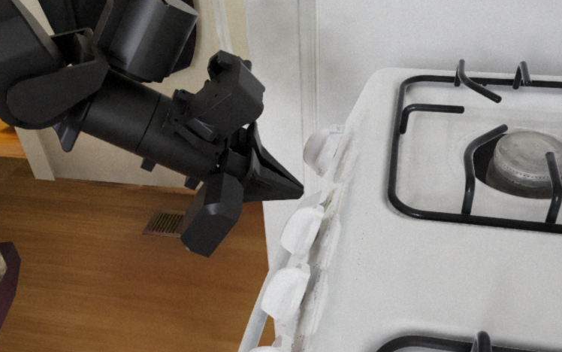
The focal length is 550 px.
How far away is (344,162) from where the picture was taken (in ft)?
1.715

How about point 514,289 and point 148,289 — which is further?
point 148,289

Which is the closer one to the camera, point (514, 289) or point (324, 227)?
point (514, 289)

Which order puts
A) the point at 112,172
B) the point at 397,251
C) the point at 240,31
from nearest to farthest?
1. the point at 397,251
2. the point at 240,31
3. the point at 112,172

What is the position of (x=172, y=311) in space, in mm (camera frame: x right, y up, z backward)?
(-306, -380, -1535)

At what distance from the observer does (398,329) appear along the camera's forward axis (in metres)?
0.323

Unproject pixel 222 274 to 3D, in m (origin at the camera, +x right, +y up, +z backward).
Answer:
(-0.177, -0.295, -1.637)

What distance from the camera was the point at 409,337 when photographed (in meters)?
0.315

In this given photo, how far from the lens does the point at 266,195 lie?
19.65 inches

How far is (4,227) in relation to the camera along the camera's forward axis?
1.884 metres

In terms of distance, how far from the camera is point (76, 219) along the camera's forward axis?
6.217ft

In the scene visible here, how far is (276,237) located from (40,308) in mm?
978

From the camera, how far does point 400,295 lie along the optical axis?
0.340 metres

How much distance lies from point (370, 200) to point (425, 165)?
0.100 m

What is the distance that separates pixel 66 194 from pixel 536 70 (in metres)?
1.760

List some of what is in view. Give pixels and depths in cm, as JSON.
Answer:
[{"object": "burner grate", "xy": [523, 225], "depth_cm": 38.6}, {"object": "stove knob", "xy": [286, 294], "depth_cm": 41.1}, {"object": "oven knob", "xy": [326, 146], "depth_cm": 55.5}]

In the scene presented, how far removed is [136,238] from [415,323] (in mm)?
1574

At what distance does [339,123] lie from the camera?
2.518 ft
